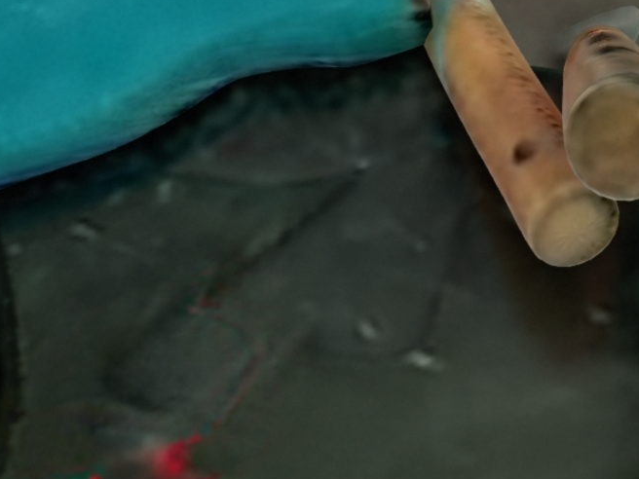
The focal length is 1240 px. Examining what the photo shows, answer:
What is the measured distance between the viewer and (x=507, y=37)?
259mm

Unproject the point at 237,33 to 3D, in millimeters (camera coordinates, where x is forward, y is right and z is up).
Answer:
(258, -17, 43)

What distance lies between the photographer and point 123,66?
10.18 inches

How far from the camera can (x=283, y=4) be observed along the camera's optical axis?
0.259 meters

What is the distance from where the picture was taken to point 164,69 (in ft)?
0.845

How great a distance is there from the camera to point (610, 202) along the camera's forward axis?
0.217m

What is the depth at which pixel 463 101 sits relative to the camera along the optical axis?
9.83 inches

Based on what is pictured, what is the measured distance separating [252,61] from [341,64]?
20mm

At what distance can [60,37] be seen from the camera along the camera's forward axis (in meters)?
0.262

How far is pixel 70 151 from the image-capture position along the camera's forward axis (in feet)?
0.883

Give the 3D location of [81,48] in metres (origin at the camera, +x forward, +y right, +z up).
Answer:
(0.261, -0.050, 0.041)
